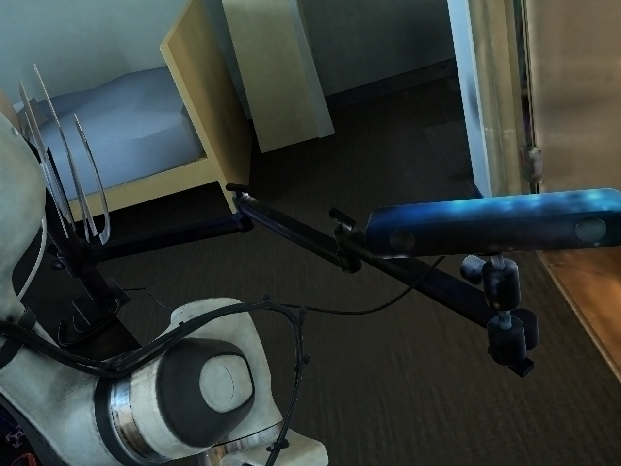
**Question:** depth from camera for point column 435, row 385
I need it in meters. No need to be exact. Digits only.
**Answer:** 1.6

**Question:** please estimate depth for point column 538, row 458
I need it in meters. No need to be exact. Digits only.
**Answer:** 1.3

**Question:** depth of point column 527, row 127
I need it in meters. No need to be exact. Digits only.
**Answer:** 1.6

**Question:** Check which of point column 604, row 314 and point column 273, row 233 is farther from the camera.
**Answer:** point column 273, row 233

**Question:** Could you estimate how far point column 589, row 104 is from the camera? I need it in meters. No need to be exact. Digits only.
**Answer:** 1.6

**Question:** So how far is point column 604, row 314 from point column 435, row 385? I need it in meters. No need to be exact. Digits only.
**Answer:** 0.5

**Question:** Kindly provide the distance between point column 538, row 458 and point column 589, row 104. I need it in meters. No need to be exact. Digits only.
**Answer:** 1.0

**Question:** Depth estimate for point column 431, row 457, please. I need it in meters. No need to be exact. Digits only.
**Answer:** 1.4

